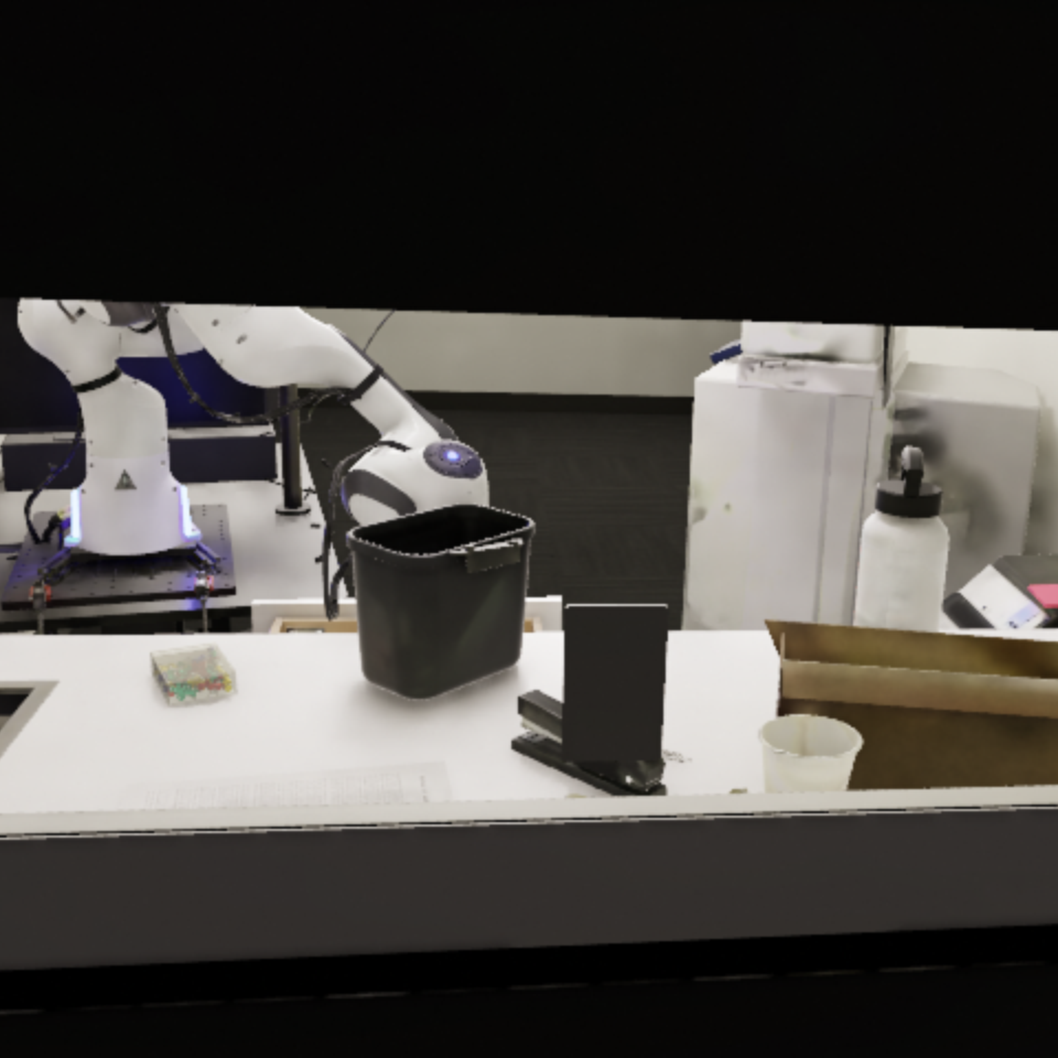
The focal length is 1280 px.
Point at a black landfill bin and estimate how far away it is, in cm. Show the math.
Position in the image: (461, 578)
Endpoints: (357, 611), (526, 592)
Size in the image = √((526 - 357)² + (611 - 592)²) = 170 px
Physical size ≈ 18.3 cm
Distance from the camera = focal length × physical size / size in the image = 1280 × 18.3 / 170 = 137.8 cm
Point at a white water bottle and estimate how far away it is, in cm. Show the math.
Position in the image: (911, 536)
Endpoints: (862, 534), (947, 543)
Size in the image = √((947 - 862)² + (543 - 534)²) = 85 px
Physical size ≈ 8.8 cm
Distance from the camera = focal length × physical size / size in the image = 1280 × 8.8 / 85 = 132.5 cm
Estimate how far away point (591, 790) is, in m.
1.170
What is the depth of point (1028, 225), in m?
0.839
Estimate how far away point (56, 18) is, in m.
0.724
